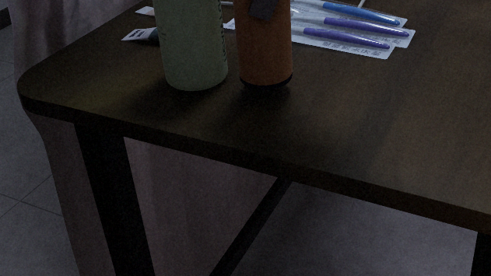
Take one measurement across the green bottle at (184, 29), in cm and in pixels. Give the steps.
Physical size ~ 6.9 cm
Opposite edges: (158, 32), (223, 25)
Apparent size = sqrt((223 - 158)**2 + (32 - 25)**2) = 65 px
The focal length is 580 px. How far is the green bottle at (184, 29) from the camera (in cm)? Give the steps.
Distance from the camera = focal length * physical size / apparent size = 580 * 6.9 / 65 = 61.6 cm
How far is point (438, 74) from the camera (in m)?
0.629
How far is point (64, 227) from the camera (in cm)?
150.9
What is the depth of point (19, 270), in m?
1.390
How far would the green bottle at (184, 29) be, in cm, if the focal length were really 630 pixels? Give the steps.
Distance from the camera = focal length * physical size / apparent size = 630 * 6.9 / 65 = 66.9 cm
